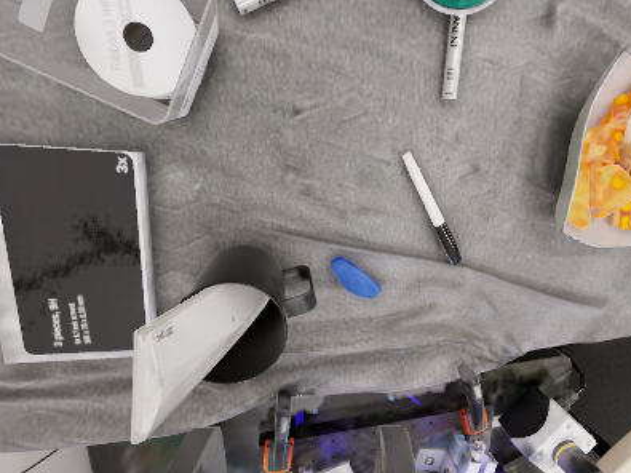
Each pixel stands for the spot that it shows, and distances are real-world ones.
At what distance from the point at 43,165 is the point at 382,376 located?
38.3 cm

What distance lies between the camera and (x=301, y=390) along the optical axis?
0.37 m

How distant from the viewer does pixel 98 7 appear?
0.24 m

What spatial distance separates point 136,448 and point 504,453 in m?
0.48

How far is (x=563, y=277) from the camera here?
38.1 cm

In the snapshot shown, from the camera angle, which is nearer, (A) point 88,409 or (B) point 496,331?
(A) point 88,409

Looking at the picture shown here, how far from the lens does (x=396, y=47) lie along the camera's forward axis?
29.3 cm

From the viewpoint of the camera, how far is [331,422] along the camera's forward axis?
1.311ft

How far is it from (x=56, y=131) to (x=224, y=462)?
31.8 cm

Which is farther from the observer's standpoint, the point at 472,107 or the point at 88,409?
the point at 88,409

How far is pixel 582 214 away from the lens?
0.31 m

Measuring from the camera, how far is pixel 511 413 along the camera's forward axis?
419 millimetres

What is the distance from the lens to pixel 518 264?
0.37 m

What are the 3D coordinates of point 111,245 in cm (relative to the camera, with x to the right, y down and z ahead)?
(-17.4, 0.7, 30.0)

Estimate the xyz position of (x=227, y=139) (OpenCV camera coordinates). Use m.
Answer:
(-0.076, -0.090, 0.301)

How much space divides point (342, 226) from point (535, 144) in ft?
0.78
